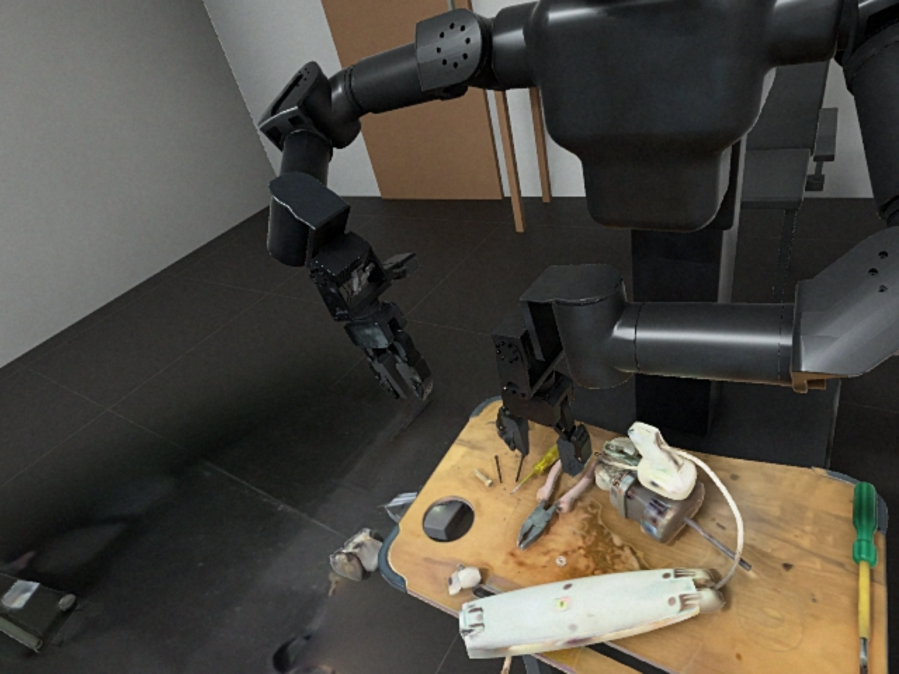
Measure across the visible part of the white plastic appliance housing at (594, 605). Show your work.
Actual size ≈ 29.5 cm
Edge pixels: (466, 644), (710, 571)
Size in pixels = √((710 - 466)² + (644 - 571)²) = 255 px
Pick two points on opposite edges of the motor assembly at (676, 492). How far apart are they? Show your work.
Actual size ≈ 10.2 cm
Edge pixels: (641, 529), (696, 472)
Size in pixels = √((696 - 641)² + (529 - 472)²) = 79 px
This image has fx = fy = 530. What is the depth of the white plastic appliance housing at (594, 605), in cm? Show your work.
Depth = focal length · actual size / size in pixels = 530 · 29.5 / 255 = 61.3 cm
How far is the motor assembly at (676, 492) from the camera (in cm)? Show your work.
Depth = focal length · actual size / size in pixels = 530 · 10.2 / 79 = 68.4 cm
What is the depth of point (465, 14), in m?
0.673
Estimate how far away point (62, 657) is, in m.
1.329
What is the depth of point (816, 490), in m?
0.709
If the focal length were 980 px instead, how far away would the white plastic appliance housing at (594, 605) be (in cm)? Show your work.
Depth = focal length · actual size / size in pixels = 980 · 29.5 / 255 = 113.4 cm
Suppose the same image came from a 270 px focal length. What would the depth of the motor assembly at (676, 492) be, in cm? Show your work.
Depth = focal length · actual size / size in pixels = 270 · 10.2 / 79 = 34.9 cm
